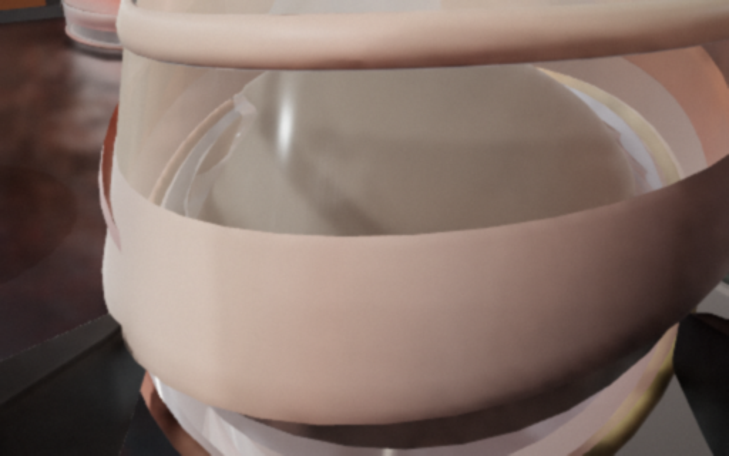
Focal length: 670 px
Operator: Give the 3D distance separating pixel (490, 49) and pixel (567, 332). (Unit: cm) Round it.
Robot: roughly 3 centimeters
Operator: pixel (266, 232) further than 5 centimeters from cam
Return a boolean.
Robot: true
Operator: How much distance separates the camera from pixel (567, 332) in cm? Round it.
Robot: roughly 8 centimeters
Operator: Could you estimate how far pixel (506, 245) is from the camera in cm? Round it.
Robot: roughly 7 centimeters
